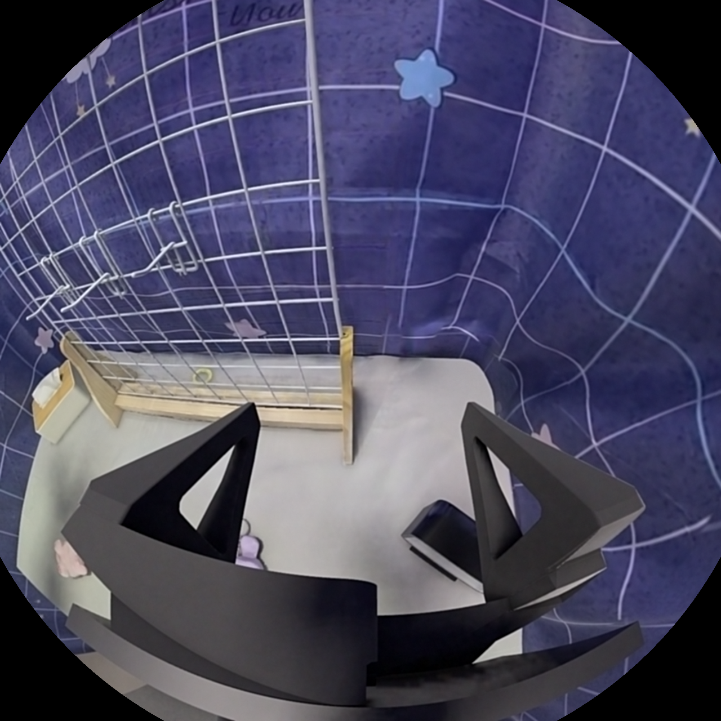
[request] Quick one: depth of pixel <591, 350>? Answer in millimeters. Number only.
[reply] 207
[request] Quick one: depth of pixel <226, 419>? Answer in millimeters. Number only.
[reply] 91
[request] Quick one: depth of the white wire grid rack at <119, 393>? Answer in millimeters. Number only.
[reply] 405
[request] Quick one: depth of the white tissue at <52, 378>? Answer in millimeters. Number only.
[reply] 355
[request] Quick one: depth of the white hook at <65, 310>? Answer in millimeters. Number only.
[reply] 136
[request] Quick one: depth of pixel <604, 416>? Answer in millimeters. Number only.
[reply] 184
